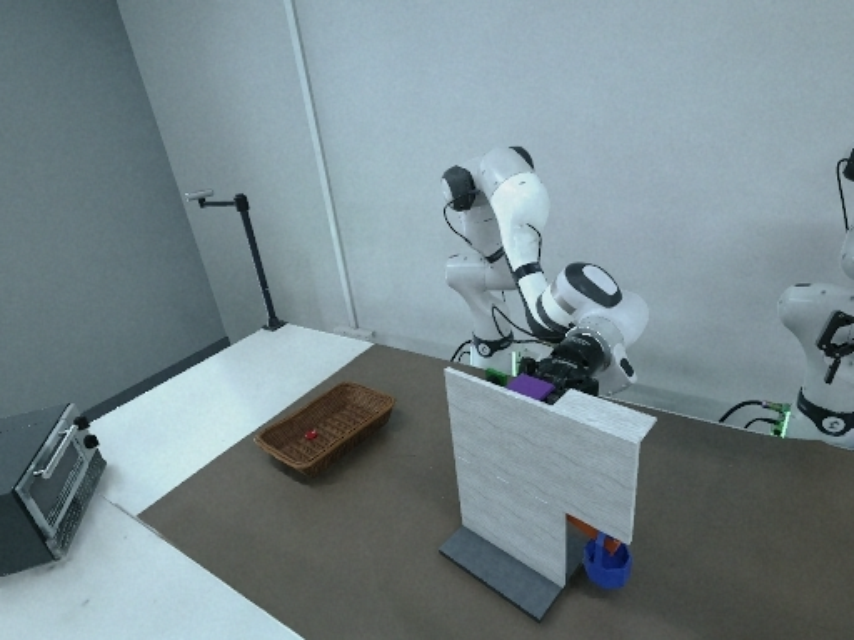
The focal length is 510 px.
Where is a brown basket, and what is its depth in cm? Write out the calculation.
Pixel: (357, 405)
Opposite edges: (280, 459), (382, 391)
Size in pixels = √((382 - 280)² + (459 - 391)²) = 123 px
True size ≈ 29.3 cm
Depth = focal length × true size / size in pixels = 510 × 29.3 / 123 = 121.5 cm
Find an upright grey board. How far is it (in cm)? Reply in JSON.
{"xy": [519, 437], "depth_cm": 71.5}
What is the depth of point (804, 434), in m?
1.105
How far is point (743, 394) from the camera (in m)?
1.640
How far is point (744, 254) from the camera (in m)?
1.467
